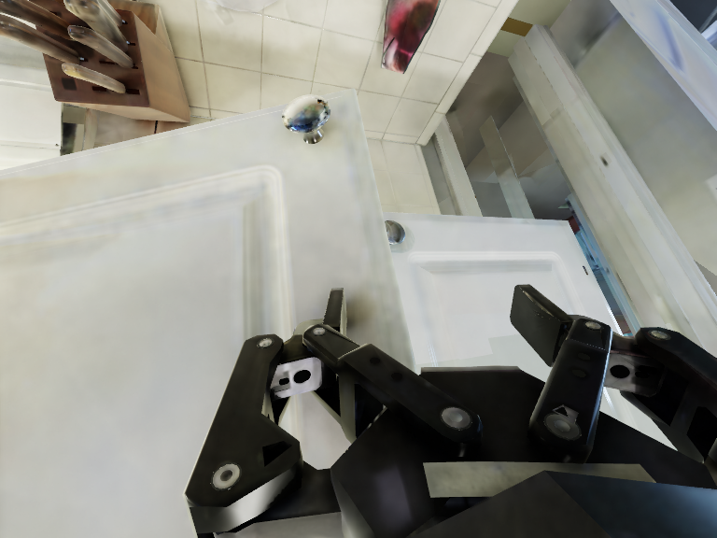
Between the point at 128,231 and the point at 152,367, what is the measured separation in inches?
3.77

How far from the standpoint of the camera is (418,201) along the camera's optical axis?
0.837 m

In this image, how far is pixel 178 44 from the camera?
0.594 metres

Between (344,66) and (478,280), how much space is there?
0.572 m

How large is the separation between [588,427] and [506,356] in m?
0.319

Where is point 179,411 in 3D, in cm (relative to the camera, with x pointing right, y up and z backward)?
(-9.0, -7.2, -15.7)

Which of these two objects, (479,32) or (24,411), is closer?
(24,411)

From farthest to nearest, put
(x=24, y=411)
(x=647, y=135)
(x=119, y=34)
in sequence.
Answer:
(x=647, y=135)
(x=119, y=34)
(x=24, y=411)

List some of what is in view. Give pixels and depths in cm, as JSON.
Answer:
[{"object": "knife", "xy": [14, 28], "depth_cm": 31.4}]

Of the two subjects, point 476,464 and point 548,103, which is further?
point 548,103

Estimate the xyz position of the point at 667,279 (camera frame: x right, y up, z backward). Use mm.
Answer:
(1084, -38, -1098)

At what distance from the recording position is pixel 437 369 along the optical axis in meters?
0.099

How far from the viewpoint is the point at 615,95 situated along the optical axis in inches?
52.13

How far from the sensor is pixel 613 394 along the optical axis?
387mm

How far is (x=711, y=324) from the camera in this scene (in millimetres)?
997

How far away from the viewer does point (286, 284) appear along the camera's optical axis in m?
0.177

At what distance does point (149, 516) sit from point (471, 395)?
157mm

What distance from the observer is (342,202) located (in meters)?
0.192
